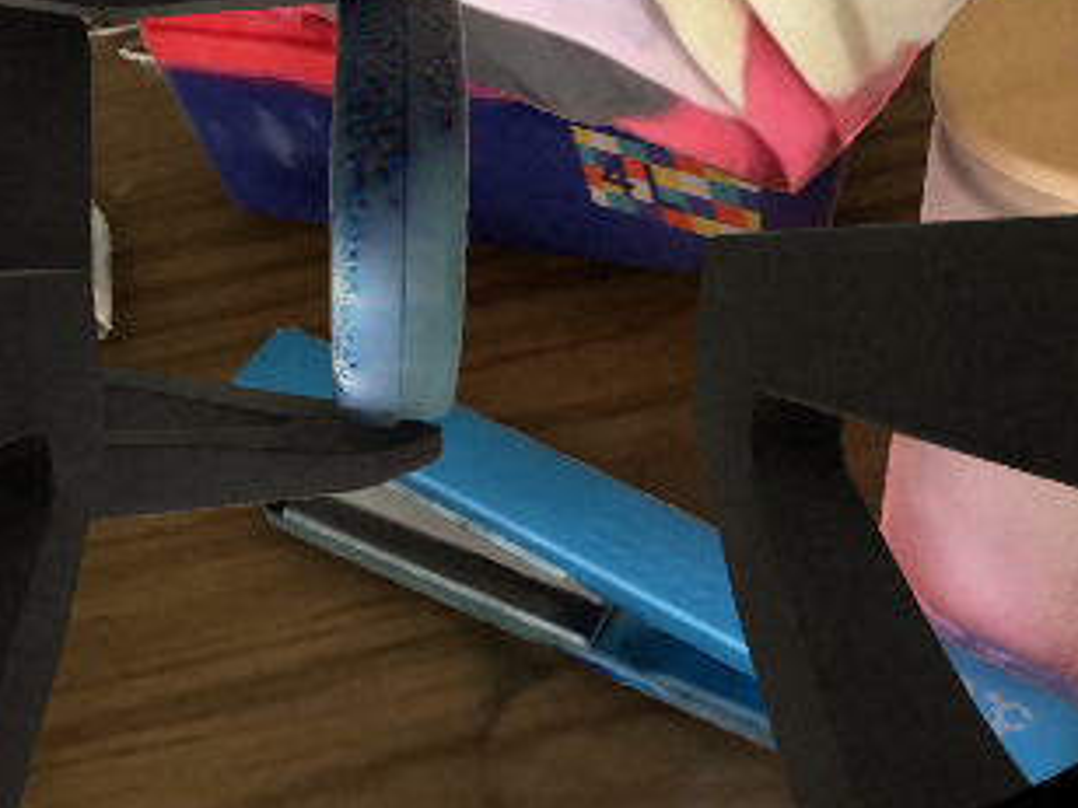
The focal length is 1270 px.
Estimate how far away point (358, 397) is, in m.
0.113
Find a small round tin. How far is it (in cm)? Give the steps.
Position in the image: (379, 61)
Edges: (329, 199), (464, 199)
Size in pixels = 464 - 329 = 135 px
Physical size ≈ 1.1 cm
Depth = focal length × physical size / size in pixels = 1270 × 1.1 / 135 = 10.3 cm
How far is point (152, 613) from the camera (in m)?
0.401
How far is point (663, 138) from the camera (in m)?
0.387
